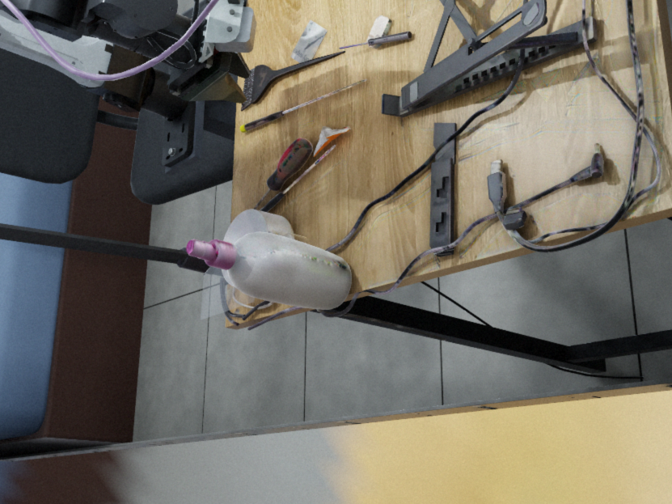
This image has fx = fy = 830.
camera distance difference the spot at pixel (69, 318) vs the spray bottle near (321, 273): 5.6 ft
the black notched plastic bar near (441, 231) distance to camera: 2.7 ft
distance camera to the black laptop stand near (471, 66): 2.5 ft
